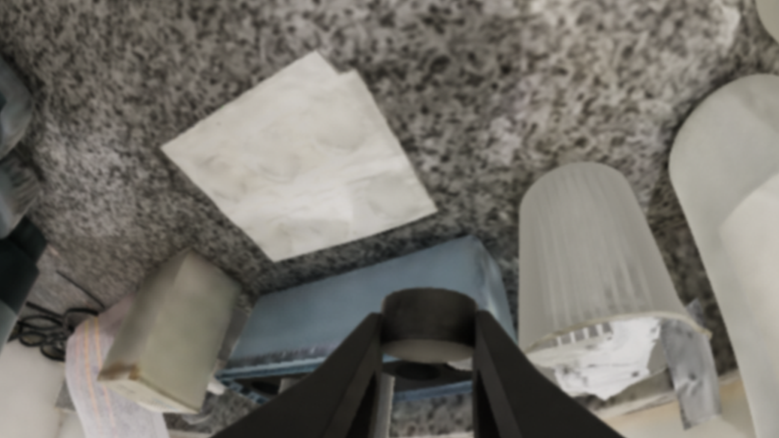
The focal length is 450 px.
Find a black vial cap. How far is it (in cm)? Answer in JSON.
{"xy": [425, 325], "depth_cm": 9.7}
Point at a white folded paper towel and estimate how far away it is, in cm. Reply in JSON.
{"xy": [320, 135], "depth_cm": 20.3}
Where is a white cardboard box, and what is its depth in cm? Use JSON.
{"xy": [163, 341], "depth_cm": 23.1}
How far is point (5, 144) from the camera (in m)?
0.182
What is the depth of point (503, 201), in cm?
23.1
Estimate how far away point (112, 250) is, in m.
0.294
